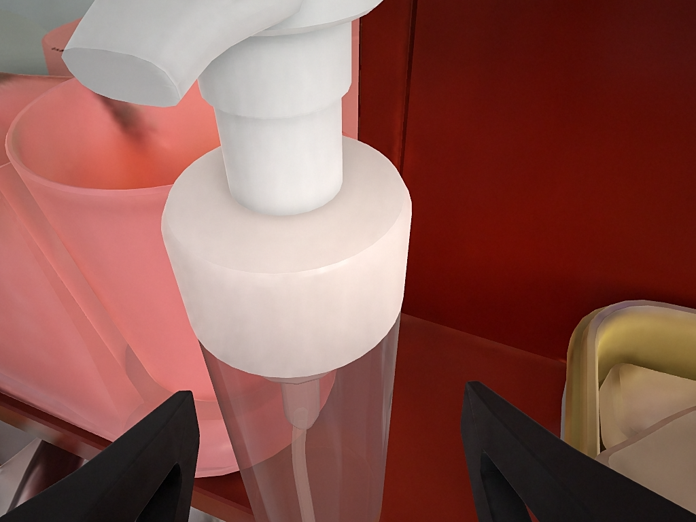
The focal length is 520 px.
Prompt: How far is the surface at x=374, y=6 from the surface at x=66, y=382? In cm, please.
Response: approximately 18.0 cm

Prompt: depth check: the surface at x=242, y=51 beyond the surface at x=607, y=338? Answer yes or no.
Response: no

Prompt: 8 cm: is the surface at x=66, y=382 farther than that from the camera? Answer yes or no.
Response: yes

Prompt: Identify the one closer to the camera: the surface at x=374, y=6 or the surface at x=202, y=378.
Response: the surface at x=374, y=6

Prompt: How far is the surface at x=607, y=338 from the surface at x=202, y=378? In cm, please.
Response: approximately 14.0 cm

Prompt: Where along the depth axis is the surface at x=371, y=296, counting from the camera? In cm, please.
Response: approximately 8.6 cm

